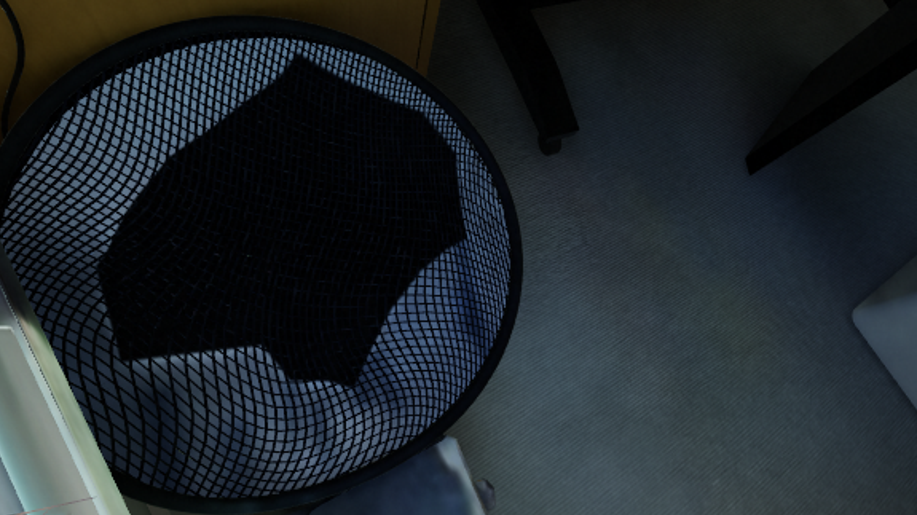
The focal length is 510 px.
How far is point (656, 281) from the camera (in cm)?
100.0
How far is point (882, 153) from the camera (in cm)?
128.4
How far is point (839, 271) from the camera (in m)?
1.128
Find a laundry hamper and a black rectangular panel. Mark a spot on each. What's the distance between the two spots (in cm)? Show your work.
Laundry hamper: at (24, 134), depth ≈ 35.2 cm
Black rectangular panel: at (807, 110), depth ≈ 101.7 cm
Offset across the image ≈ 98.3 cm
Depth offset = 101.7 - 35.2 = 66.5 cm
Distance = √(offset across the image² + depth offset²) = √(98.3² + 66.5²) = 118.7 cm
